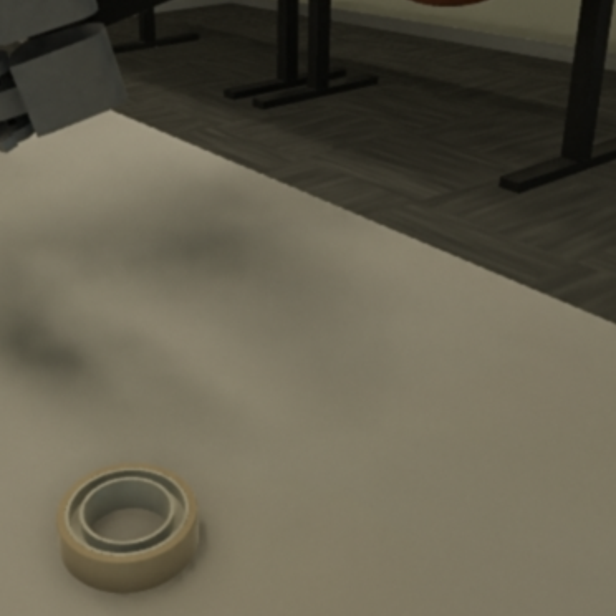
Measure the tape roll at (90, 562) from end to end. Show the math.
True span ~ 4.0 cm
Edge pixels: (56, 528), (198, 528)
Span in the image = 198 - 56 = 142 px
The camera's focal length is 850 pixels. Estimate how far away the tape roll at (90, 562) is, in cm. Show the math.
Distance = focal length * true span / span in the image = 850 * 4.0 / 142 = 23.9 cm
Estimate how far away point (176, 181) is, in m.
0.54
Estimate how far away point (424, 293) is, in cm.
38.5
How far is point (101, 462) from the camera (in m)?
0.28
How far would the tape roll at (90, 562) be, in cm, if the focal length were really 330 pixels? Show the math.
Distance = focal length * true span / span in the image = 330 * 4.0 / 142 = 9.3 cm
